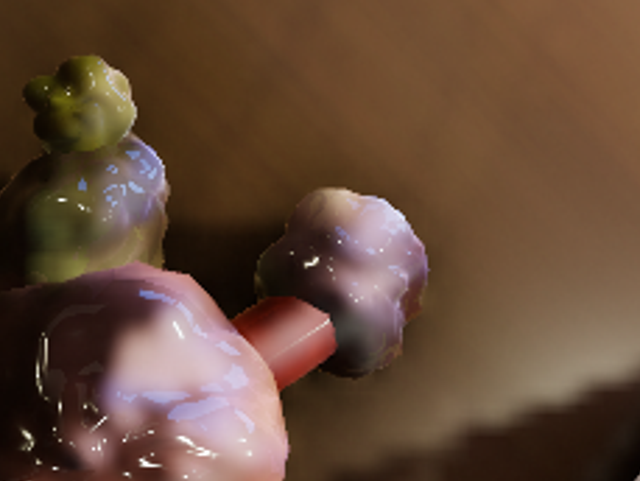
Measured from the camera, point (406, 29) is 25 centimetres away.
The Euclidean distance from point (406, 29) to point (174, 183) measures 5 centimetres.
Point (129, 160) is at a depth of 21 centimetres.
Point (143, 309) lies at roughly 19 centimetres from the camera.
